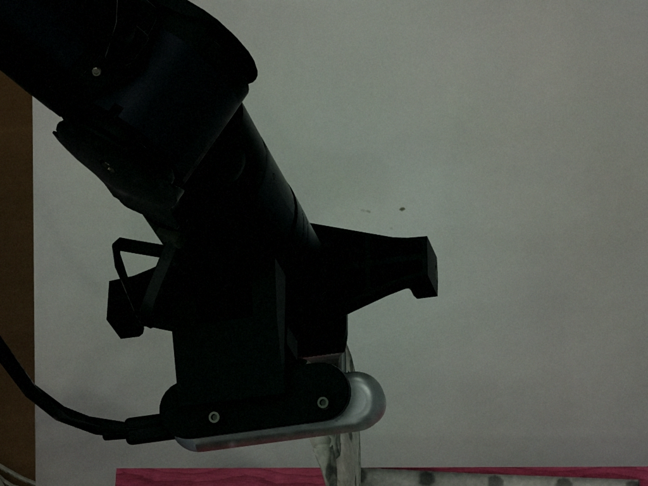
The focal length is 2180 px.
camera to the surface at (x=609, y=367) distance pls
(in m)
1.28 m.
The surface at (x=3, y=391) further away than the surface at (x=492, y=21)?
Yes.
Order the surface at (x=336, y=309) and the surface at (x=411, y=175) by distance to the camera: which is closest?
The surface at (x=336, y=309).
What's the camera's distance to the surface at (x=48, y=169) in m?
1.36 m.
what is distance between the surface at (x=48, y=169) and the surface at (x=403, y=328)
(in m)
0.25 m.
